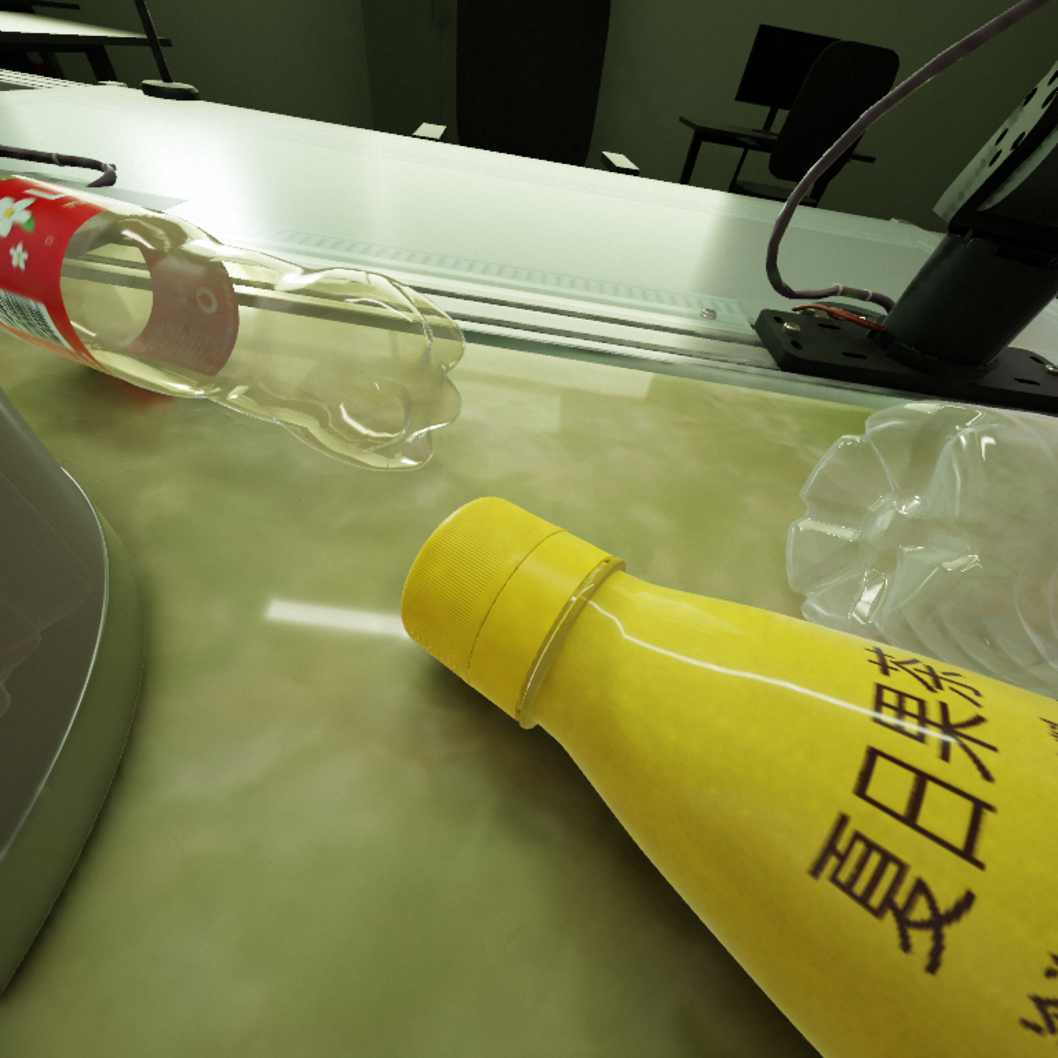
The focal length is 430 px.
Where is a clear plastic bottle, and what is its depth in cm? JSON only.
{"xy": [378, 401], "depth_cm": 11.8}
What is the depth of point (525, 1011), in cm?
7.3
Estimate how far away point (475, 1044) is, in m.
0.07
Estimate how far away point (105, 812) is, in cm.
8.3
